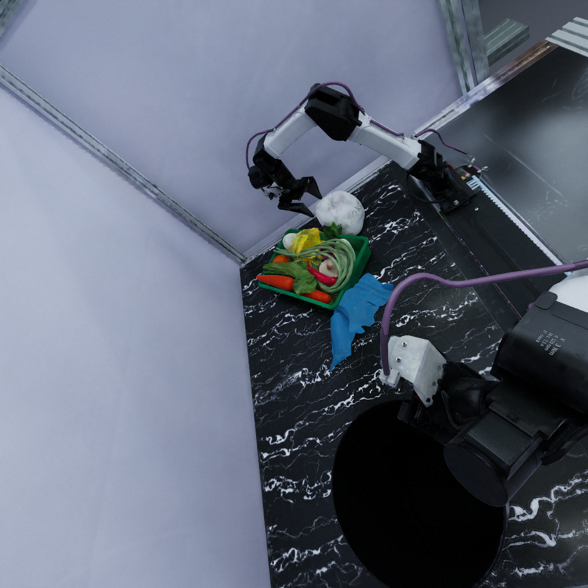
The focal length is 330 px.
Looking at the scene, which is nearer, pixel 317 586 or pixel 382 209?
pixel 317 586

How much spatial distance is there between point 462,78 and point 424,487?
1192 mm

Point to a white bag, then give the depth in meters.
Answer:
(329, 208), 1.036 meters

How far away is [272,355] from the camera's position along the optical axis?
1.066m

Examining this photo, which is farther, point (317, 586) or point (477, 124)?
point (477, 124)

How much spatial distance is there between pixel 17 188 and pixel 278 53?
2.485 feet

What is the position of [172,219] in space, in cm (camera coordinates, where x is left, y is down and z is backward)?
(45.1, -27.6, -121.4)

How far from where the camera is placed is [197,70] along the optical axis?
92.5 cm

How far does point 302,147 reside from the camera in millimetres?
1150

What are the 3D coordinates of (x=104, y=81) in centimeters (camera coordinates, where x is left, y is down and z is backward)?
(52.6, -58.8, -90.5)

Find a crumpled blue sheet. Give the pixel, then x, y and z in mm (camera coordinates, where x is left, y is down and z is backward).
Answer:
(361, 313), at (-188, 55, -910)

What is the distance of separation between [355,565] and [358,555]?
0.999 feet

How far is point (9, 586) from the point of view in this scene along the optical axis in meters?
0.429

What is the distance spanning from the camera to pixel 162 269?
1.021 metres

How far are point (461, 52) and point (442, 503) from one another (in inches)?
48.46

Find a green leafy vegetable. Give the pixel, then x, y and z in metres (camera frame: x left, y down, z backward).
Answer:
(291, 272), at (0.007, -0.071, -1.082)

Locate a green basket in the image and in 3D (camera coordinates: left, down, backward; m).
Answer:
[359, 242], at (-0.201, -0.158, -1.007)

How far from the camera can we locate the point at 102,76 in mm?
896

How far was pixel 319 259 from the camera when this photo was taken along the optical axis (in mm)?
1106

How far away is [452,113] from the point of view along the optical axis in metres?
1.107

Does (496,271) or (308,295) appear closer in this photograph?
(496,271)
